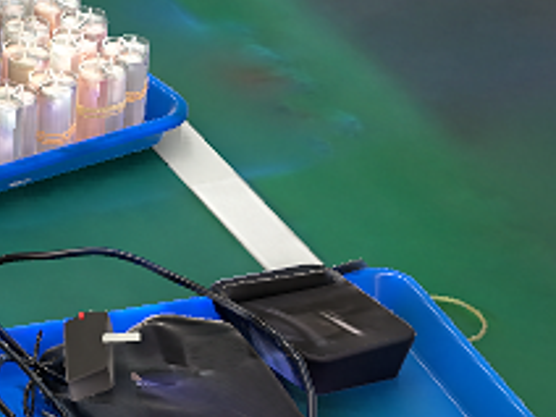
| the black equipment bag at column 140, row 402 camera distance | 2.79 metres |
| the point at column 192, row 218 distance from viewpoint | 3.06 metres |
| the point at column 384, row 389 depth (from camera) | 2.89 metres |
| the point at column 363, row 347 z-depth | 2.86 metres |
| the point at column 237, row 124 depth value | 3.19 metres |
